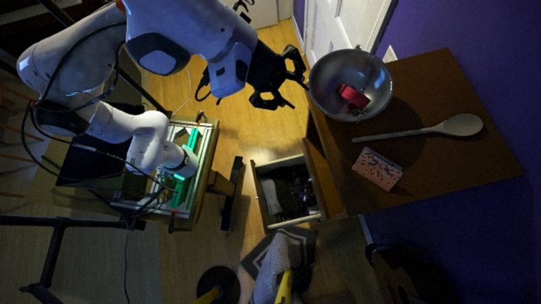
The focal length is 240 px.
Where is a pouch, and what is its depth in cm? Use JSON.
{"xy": [280, 201], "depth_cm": 116.5}
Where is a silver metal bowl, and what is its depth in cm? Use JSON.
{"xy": [382, 90], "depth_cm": 58.4}
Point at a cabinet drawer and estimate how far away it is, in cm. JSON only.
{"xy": [313, 171], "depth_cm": 97.3}
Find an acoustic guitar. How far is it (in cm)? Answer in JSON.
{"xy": [392, 264], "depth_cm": 110.0}
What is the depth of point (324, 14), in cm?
160.2
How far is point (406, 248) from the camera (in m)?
1.126
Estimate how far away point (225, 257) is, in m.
1.926
